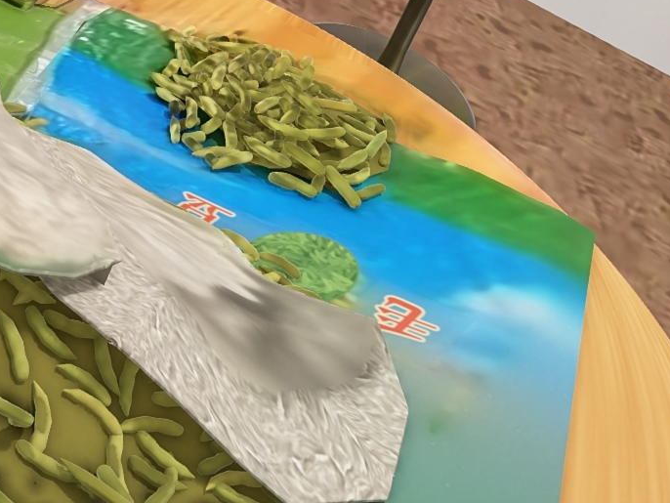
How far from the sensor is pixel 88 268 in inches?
42.75

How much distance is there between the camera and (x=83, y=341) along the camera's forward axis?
1.12 metres

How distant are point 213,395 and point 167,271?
106mm

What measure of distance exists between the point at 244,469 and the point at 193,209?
1.003ft

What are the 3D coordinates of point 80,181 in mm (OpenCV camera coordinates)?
(-190, -53, 1243)

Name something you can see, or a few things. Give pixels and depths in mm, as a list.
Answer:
- gray cloth [301, 415]: 1191 mm

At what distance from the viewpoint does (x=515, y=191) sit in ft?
5.18

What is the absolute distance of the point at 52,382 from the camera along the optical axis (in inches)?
43.10

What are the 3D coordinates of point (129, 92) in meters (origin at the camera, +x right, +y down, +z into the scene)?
(-0.180, -0.140, 1.459)

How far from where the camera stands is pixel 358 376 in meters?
1.26

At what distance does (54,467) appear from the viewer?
1.07 meters

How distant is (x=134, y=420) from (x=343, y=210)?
1.296 feet

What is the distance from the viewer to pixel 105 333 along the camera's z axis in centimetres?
109.1

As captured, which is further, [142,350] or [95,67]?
[95,67]

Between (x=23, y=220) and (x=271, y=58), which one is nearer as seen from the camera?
(x=23, y=220)

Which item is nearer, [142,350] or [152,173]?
[142,350]

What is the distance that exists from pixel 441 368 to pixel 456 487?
0.13m

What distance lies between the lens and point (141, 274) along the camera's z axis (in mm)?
1160
